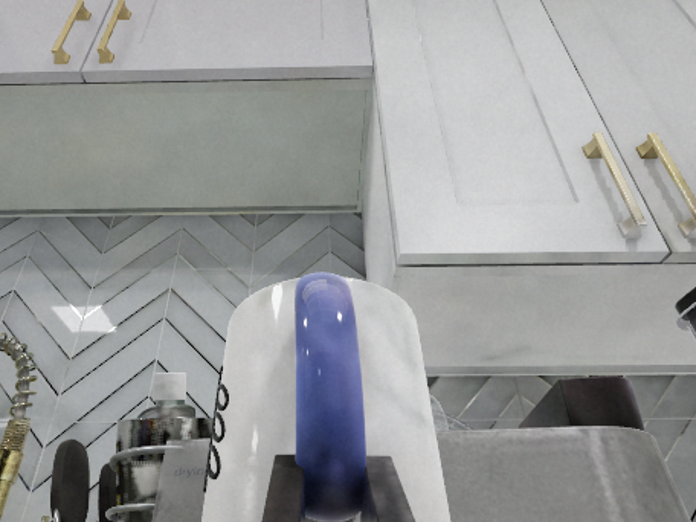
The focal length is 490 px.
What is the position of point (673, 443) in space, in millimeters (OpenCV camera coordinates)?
(488, 277, 761)

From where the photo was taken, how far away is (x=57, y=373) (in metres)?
0.778

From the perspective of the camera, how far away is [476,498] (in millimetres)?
262

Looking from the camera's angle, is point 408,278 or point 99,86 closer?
point 408,278

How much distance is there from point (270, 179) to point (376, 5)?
0.350m

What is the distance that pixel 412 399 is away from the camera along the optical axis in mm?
159

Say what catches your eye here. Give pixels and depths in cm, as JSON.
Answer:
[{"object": "cabinet door", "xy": [509, 84], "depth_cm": 75.2}]

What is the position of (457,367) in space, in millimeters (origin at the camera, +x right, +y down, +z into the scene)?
(177, 176, 811)

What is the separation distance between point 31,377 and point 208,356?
26.3cm

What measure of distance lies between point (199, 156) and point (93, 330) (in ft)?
1.205

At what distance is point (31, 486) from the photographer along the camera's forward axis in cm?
66.9

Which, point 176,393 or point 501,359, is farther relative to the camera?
point 501,359

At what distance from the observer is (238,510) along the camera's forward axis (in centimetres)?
12.9

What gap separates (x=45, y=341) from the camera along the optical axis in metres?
0.813

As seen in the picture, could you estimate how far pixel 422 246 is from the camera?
0.554 meters

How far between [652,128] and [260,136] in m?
0.588

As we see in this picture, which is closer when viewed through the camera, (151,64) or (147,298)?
(151,64)

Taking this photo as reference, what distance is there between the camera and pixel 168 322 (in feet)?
2.779
